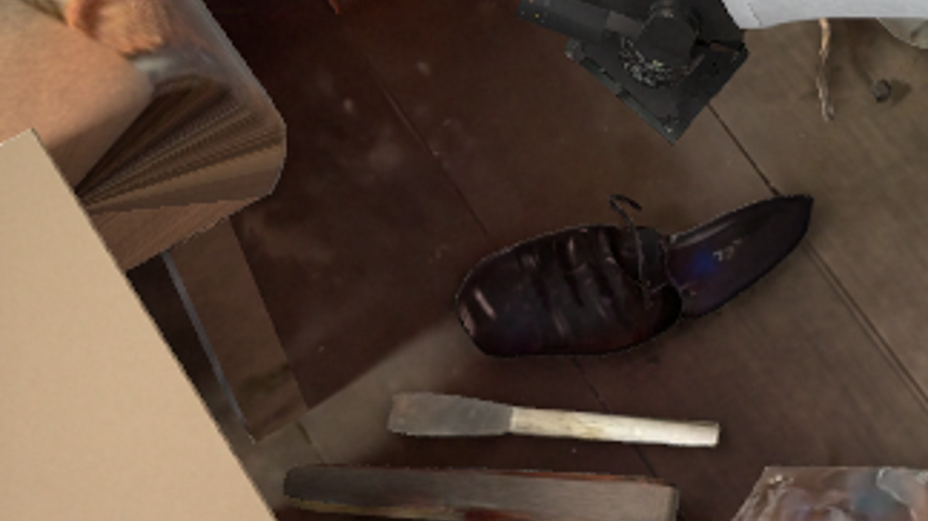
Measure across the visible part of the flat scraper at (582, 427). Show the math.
Actual span: about 24.4 cm
Opposite edges: (389, 410), (718, 440)
Span in pixels = sqrt((718 - 389)^2 + (440 - 410)^2) = 330 px
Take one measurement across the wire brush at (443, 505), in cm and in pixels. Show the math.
Actual span: about 28.5 cm
Opposite edges: (284, 497), (675, 518)
Span in pixels = sqrt((675 - 284)^2 + (518 - 497)^2) = 392 px
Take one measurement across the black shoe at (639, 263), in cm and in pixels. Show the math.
Actual span: about 25.9 cm
Opposite edges: (472, 343), (787, 194)
Span in pixels = sqrt((787 - 472)^2 + (343 - 194)^2) = 348 px
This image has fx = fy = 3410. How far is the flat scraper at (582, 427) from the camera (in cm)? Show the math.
Distance from the camera = focal length * actual span / span in pixels = 3410 * 24.4 / 330 = 252.1 cm
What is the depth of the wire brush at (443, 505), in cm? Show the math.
Distance from the camera = focal length * actual span / span in pixels = 3410 * 28.5 / 392 = 247.9 cm
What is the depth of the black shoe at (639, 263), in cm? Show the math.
Distance from the camera = focal length * actual span / span in pixels = 3410 * 25.9 / 348 = 253.8 cm
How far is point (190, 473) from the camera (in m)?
1.916
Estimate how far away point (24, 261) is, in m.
1.997
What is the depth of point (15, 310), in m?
1.981
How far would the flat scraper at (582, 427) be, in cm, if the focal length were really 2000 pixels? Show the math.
Distance from the camera = focal length * actual span / span in pixels = 2000 * 24.4 / 330 = 147.9 cm
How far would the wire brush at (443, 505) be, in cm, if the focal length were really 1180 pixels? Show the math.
Distance from the camera = focal length * actual span / span in pixels = 1180 * 28.5 / 392 = 85.8 cm
